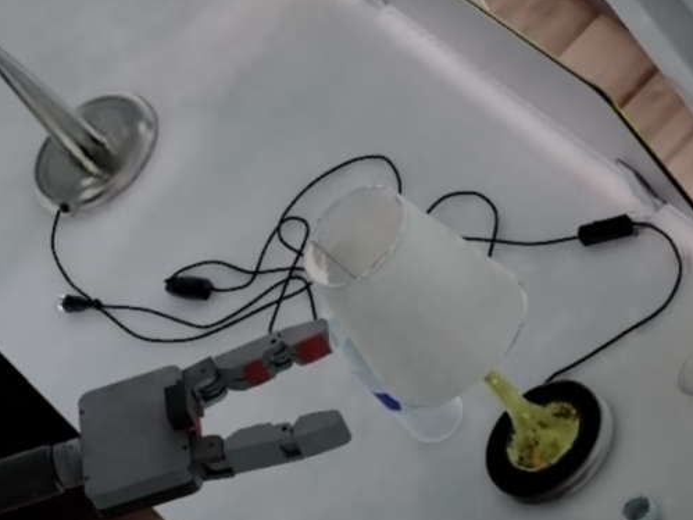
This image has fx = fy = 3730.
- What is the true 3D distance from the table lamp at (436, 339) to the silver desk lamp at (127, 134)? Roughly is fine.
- It comes to 3 feet.
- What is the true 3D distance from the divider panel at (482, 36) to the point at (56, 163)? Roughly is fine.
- It comes to 2 feet.
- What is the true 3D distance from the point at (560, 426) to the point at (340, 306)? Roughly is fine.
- It comes to 1 foot.
